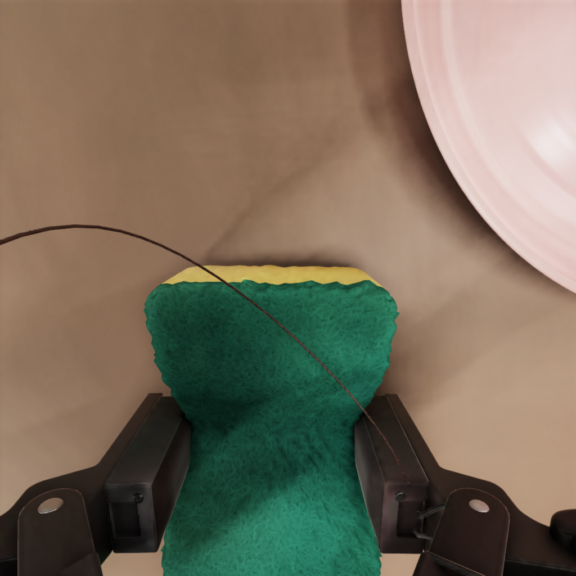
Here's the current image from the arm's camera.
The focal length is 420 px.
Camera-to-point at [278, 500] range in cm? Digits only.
12.6
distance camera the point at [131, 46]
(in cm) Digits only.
13.3
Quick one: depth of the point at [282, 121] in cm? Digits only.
13.7
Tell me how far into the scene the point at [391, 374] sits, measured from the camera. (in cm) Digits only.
15.4
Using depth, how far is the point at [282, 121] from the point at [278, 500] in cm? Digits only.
11.9
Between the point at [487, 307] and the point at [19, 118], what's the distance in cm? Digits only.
17.2
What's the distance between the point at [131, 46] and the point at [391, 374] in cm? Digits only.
14.2
